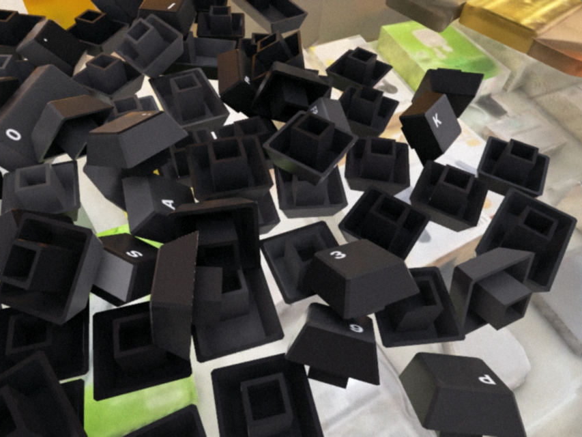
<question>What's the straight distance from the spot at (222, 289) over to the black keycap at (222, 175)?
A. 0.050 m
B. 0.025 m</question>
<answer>B. 0.025 m</answer>
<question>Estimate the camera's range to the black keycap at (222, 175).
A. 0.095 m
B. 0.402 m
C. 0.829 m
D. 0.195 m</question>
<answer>A. 0.095 m</answer>
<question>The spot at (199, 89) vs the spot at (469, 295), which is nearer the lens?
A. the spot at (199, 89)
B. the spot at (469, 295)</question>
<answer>B. the spot at (469, 295)</answer>
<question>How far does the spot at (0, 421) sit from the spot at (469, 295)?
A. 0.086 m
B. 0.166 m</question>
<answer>A. 0.086 m</answer>
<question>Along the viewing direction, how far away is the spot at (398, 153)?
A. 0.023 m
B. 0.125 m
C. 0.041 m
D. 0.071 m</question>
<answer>B. 0.125 m</answer>
